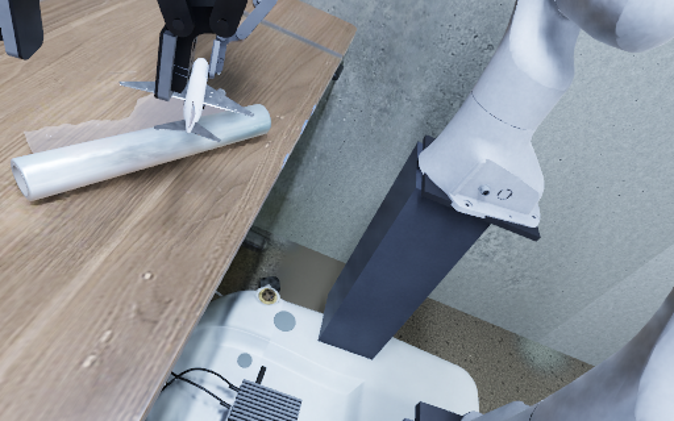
### Work out how far the spot at pixel column 283, row 130 is from the camera's viewpoint.
66.6 cm

### Compute the norm of the vector from the spot at pixel column 589, row 123 to the spot at pixel column 319, row 67.
75.7 cm

### What's the camera's distance to the spot at pixel column 414, row 225?
72.4 cm

### How far is the spot at pixel column 300, row 50 from me, looking through this camera?
88.3 cm

### From where the camera is, is the spot at pixel column 319, row 67 the more distant one compared to the spot at pixel column 589, row 123? Reply YES or NO.
NO

### depth from camera for the spot at pixel column 523, row 336
174.2 cm

### What's the distance between the spot at pixel column 414, row 225 and the spot at pixel column 523, row 336?
129.0 cm

### camera to the spot at pixel column 561, row 232 distance pls
137.5 cm

